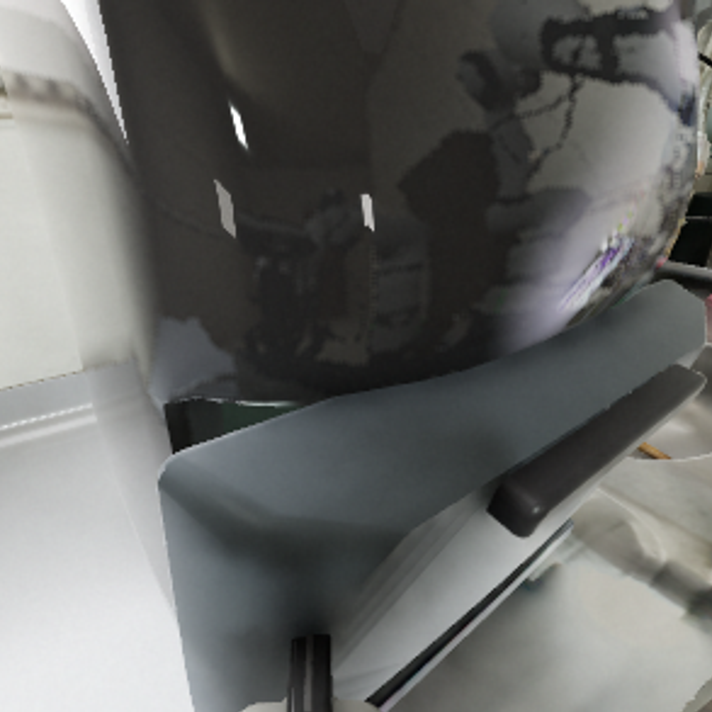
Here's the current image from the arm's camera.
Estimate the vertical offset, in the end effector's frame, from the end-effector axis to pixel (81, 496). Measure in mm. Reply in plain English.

In the end effector's frame, the vertical correction needed to align with pixel (81, 496) is 68 mm down.

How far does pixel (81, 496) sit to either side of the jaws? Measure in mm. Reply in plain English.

Relative to the jaws, the side-to-side position of pixel (81, 496) is 224 mm to the left.

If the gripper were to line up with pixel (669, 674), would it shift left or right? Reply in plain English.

Relative to the end effector, pixel (669, 674) falls on the right.

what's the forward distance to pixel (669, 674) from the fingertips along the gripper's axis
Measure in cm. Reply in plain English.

The remaining forward travel before the fingers are even with pixel (669, 674) is 11.6 cm.

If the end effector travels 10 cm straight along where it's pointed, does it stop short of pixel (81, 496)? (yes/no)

yes

